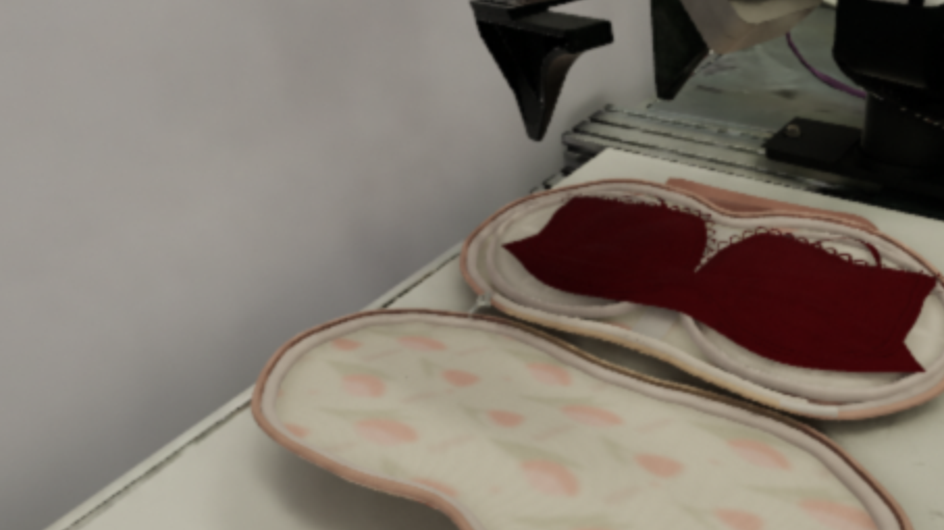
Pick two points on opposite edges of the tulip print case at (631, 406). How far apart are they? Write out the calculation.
True size ≈ 31.2 cm
Opposite edges: (307, 330), (856, 459)
Size in the image = √((856 - 307)² + (459 - 330)²) = 564 px
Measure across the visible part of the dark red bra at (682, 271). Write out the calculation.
True size ≈ 25.4 cm
Opposite edges: (526, 238), (915, 322)
Size in the image = √((915 - 526)² + (322 - 238)²) = 398 px
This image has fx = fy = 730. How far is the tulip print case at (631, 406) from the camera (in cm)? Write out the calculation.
Distance = focal length · true size / size in the image = 730 · 31.2 / 564 = 40.4 cm
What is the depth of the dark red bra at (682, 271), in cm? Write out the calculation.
Distance = focal length · true size / size in the image = 730 · 25.4 / 398 = 46.6 cm
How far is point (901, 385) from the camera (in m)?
0.384
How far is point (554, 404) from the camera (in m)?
0.406
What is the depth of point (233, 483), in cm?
41.6
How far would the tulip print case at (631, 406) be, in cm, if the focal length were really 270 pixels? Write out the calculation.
Distance = focal length · true size / size in the image = 270 · 31.2 / 564 = 14.9 cm
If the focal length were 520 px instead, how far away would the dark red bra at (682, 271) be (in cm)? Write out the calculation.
Distance = focal length · true size / size in the image = 520 · 25.4 / 398 = 33.2 cm
